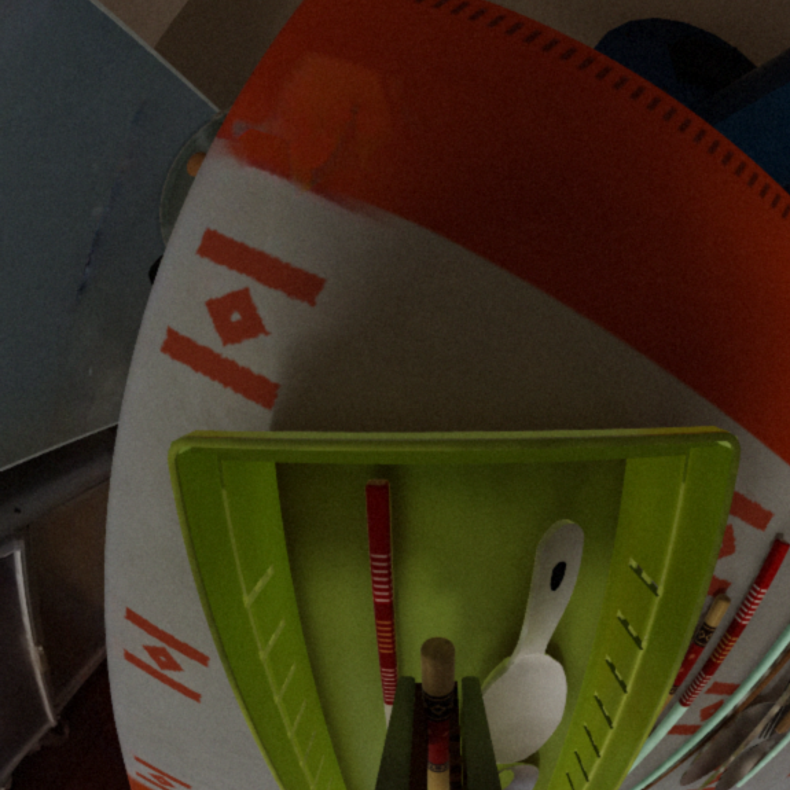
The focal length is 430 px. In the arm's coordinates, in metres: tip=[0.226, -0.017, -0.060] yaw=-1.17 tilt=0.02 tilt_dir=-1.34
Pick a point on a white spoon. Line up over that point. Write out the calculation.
White spoon: at (540, 686)
Going straight down, the gripper lands at: (436, 605)
Gap right in the image ~ 0.039 m
Gap up in the image ~ -0.041 m
Image right, in the arm's axes = (cos(yaw), sin(yaw)) = (cos(-1.17), sin(-1.17)) = (0.390, -0.921)
Image up, in the arm's axes = (-sin(yaw), cos(yaw)) = (0.921, 0.390)
Move = gap right * image right + gap up * image up = 0.039 * (0.390, -0.921) + (-0.041) * (0.921, 0.390) = (-0.023, -0.052) m
Target = tip + move = (0.226, -0.017) + (-0.023, -0.052) = (0.203, -0.069) m
Length of the move = sqrt((-0.023)**2 + (-0.052)**2) = 0.057 m
Lined up before the move (within 0.02 m)? 0.057 >= 0.02, so no
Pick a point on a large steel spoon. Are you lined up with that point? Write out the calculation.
Large steel spoon: at (705, 759)
Going straight down, the gripper lands at: (436, 605)
Gap right in the image ~ 0.150 m
Gap up in the image ~ -0.140 m
Image right, in the arm's axes = (cos(yaw), sin(yaw)) = (cos(-1.17), sin(-1.17)) = (0.390, -0.921)
Image up, in the arm's axes = (-sin(yaw), cos(yaw)) = (0.921, 0.390)
Move = gap right * image right + gap up * image up = 0.150 * (0.390, -0.921) + (-0.140) * (0.921, 0.390) = (-0.070, -0.193) m
Target = tip + move = (0.226, -0.017) + (-0.070, -0.193) = (0.156, -0.210) m
Length of the move = sqrt((-0.070)**2 + (-0.193)**2) = 0.205 m
Lined up (within 0.02 m)? 0.205 >= 0.02, so no
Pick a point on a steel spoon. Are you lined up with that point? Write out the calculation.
Steel spoon: at (746, 761)
Going straight down, the gripper lands at: (436, 605)
Gap right in the image ~ 0.193 m
Gap up in the image ~ -0.163 m
Image right, in the arm's axes = (cos(yaw), sin(yaw)) = (cos(-1.17), sin(-1.17)) = (0.390, -0.921)
Image up, in the arm's axes = (-sin(yaw), cos(yaw)) = (0.921, 0.390)
Move = gap right * image right + gap up * image up = 0.193 * (0.390, -0.921) + (-0.163) * (0.921, 0.390) = (-0.075, -0.241) m
Target = tip + move = (0.226, -0.017) + (-0.075, -0.241) = (0.151, -0.258) m
Length of the move = sqrt((-0.075)**2 + (-0.241)**2) = 0.252 m
Lined up (within 0.02 m)? 0.252 >= 0.02, so no
